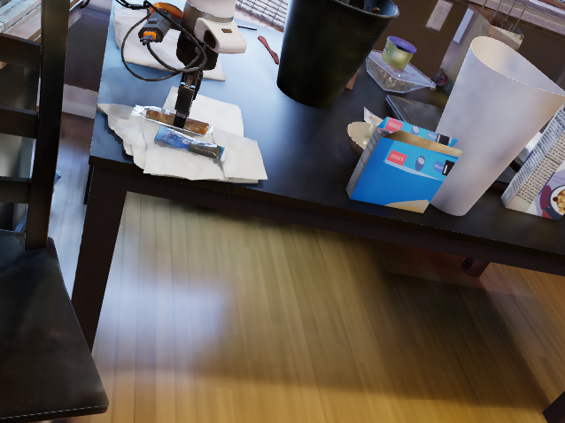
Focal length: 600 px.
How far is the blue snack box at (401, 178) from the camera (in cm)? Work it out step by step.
Physical span ≈ 17.5 cm
Opposite edges: (392, 207), (419, 127)
Apparent span = √((419 - 392)² + (207 - 127)²) = 84 px
Depth = focal length × physical span / apparent span = 600 × 17.5 / 84 = 125.0 cm
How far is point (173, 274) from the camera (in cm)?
204.0
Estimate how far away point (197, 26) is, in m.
1.024
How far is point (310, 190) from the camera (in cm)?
122.5
